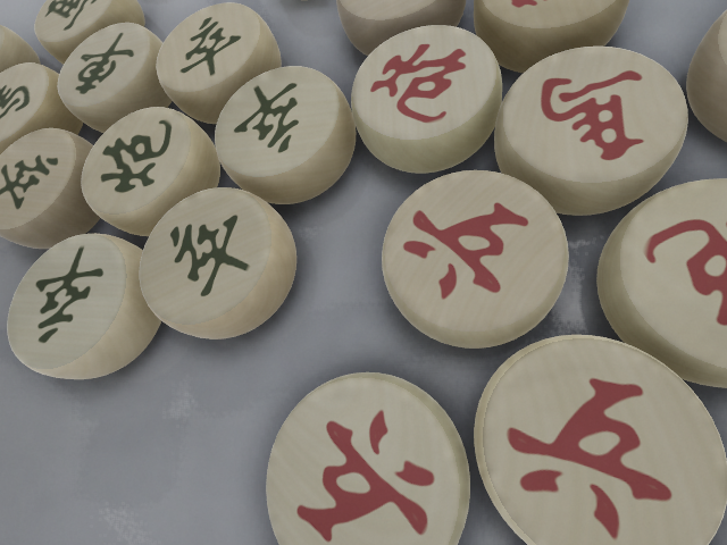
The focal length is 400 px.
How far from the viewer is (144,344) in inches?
4.03

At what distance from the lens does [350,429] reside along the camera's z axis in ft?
0.23

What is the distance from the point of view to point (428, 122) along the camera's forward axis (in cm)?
8.9

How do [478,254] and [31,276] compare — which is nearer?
[478,254]

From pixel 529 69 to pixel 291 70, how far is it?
0.06 metres

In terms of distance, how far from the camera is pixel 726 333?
0.06 m

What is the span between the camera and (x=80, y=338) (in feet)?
0.31

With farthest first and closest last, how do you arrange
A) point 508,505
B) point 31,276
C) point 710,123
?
1. point 31,276
2. point 710,123
3. point 508,505

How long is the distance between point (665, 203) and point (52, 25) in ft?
0.63

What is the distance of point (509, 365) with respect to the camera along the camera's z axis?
0.07 meters

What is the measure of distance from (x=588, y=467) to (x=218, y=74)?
0.12 metres

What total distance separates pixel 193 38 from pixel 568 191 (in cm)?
11.3

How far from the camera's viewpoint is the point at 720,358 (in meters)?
0.06

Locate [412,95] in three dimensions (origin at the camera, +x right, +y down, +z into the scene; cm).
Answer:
(1.1, -4.1, 9.2)

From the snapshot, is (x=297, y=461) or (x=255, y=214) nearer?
(x=297, y=461)

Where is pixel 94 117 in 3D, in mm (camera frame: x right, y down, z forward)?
(-81, -47, 126)

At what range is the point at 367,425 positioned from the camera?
2.77 inches

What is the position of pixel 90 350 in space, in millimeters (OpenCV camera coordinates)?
(-61, 17, 92)

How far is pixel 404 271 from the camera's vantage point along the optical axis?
3.08 inches

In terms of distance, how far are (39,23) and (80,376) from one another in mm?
132

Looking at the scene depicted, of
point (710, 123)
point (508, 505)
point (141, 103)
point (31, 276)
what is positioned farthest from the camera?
point (141, 103)

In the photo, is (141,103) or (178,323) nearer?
(178,323)
